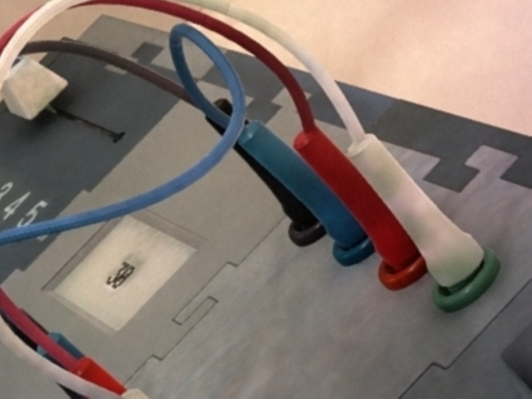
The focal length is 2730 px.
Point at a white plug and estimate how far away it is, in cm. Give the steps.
Pixel: (445, 264)
Edges: (348, 148), (469, 274)
Span in pixels = √((469 − 348)² + (274 − 148)²) = 175 px
Real span ≈ 3.1 cm
Depth = focal length × real span / span in pixels = 2730 × 3.1 / 175 = 48.4 cm
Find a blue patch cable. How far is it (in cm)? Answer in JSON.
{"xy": [177, 51], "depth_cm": 49.9}
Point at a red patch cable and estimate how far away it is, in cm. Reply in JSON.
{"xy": [250, 46], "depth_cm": 48.4}
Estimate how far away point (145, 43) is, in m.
0.703
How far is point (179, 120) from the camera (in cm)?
64.2
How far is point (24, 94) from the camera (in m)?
0.707
